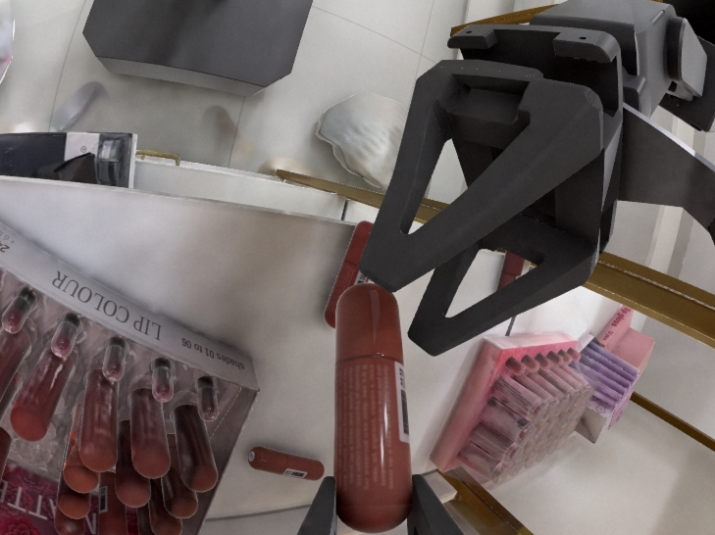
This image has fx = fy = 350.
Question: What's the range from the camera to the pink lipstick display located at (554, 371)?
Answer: Roughly 359 mm

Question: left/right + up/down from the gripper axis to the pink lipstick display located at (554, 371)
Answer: 234 mm to the right; 148 mm down

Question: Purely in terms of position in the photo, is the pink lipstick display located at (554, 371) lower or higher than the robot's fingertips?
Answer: Higher

